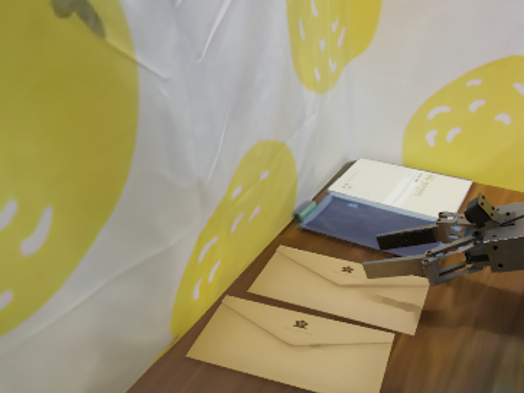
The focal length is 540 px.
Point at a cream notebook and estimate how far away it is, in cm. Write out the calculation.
Location: (413, 197)
Endpoints: (341, 176), (463, 200)
Size in the image = √((463 − 341)² + (200 − 176)²) = 124 px
Actual size ≈ 20.2 cm
Depth = focal length × actual size ÷ size in the image = 540 × 20.2 ÷ 124 = 88.0 cm
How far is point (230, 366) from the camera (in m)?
0.582
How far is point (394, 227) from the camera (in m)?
0.788
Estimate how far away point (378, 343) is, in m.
0.605
